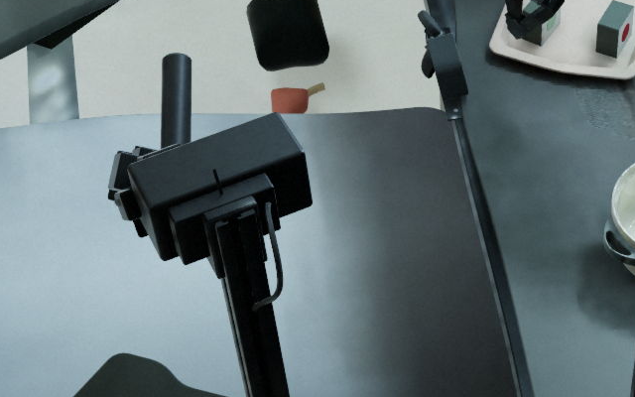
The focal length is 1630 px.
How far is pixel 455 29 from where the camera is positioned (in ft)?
5.094

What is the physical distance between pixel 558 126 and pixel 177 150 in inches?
23.68

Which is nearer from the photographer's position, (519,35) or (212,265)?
(212,265)

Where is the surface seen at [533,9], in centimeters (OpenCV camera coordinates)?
(20.0, -17.5, 150.6)

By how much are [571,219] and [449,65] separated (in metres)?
0.181

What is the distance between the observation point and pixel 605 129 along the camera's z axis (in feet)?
4.770

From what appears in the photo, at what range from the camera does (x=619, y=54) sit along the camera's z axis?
1510mm

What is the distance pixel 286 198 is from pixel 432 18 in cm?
62.5

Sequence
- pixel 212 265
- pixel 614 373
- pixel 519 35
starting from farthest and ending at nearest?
pixel 519 35
pixel 614 373
pixel 212 265

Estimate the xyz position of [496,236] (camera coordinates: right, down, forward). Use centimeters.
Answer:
(15.2, 3.2, 138.1)

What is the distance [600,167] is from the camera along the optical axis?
142.5 centimetres

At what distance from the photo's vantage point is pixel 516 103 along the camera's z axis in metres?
1.483

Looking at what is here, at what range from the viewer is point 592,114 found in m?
1.467

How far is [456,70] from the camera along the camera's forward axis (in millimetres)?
1456

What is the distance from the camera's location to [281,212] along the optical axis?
3.112 feet

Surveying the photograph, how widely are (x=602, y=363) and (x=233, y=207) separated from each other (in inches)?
19.10

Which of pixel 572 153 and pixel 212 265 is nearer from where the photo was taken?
pixel 212 265

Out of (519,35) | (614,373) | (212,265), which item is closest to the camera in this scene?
(212,265)

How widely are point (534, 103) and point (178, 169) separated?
62.4 centimetres

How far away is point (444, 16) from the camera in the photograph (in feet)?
5.144

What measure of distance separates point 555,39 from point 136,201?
697 mm

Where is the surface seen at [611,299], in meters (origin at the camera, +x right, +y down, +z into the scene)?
(0.240, 0.082, 1.329)
